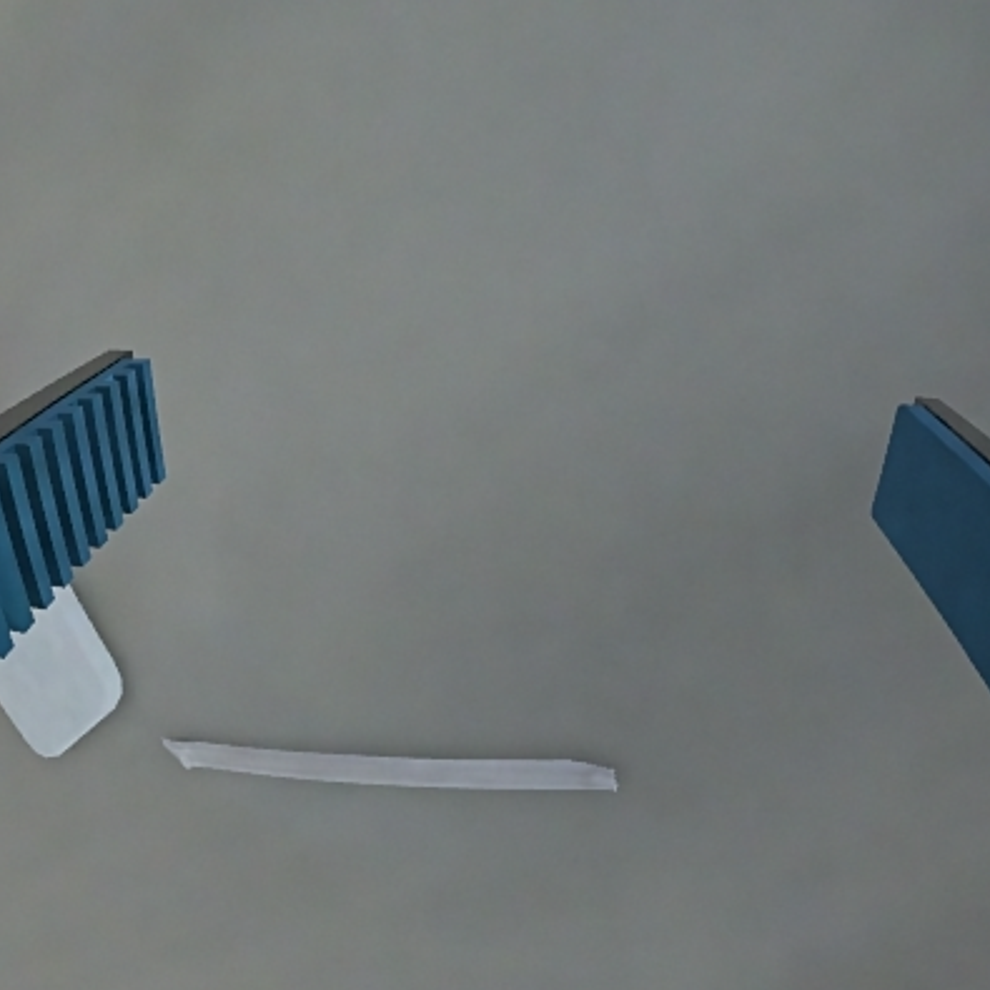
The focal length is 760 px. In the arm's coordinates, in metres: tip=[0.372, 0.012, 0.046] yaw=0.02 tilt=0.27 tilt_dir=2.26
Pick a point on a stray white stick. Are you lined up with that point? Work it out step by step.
Stray white stick: pixel (585, 778)
Where the gripper would land: (593, 367)
Offset right in the image: about 0.008 m
Offset up in the image: about -0.111 m
Image right, in the arm's axes = (cos(yaw), sin(yaw)) = (cos(0.02), sin(0.02)) = (1.000, 0.020)
Image up, in the arm's axes = (-sin(yaw), cos(yaw)) = (-0.020, 1.000)
Move = offset right * image right + offset up * image up = 0.008 * (1.000, 0.020) + (-0.111) * (-0.020, 1.000) = (0.010, -0.111) m
Target = tip + move = (0.372, 0.012) + (0.010, -0.111) = (0.382, -0.099) m
Length of the move = sqrt(0.010^2 + (-0.111)^2) = 0.111 m
Lined up (within 0.02 m)? 0.111 >= 0.02, so no
